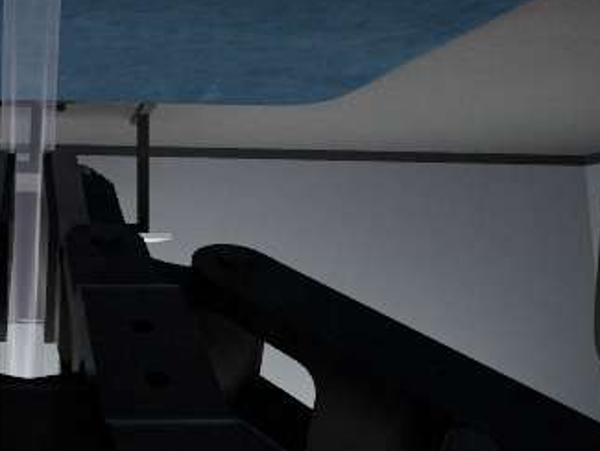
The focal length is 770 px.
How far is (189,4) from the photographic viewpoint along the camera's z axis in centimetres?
42.2

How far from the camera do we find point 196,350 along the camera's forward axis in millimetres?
83

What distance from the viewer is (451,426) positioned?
0.09 m

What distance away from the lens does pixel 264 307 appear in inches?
4.07

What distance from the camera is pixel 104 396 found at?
0.239ft

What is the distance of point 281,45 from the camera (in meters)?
0.52

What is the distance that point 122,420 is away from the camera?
0.07 m

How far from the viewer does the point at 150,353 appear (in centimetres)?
8.0

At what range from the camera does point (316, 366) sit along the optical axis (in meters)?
0.10
